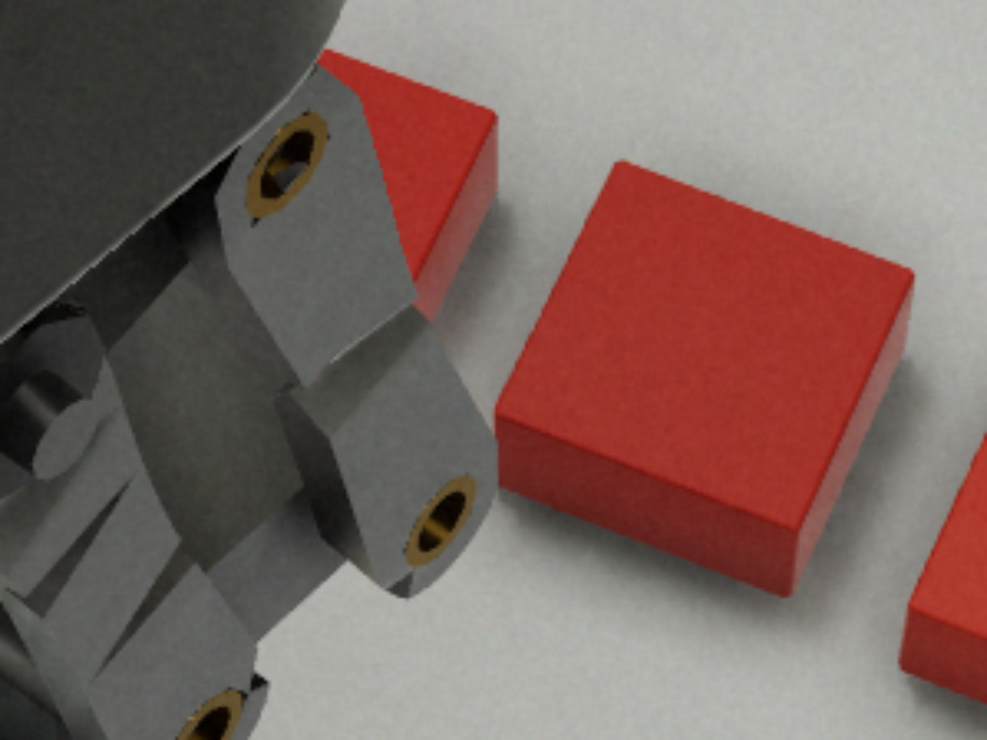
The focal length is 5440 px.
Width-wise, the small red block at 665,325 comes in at 1.2 inches.
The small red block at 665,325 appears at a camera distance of 18.2 inches.
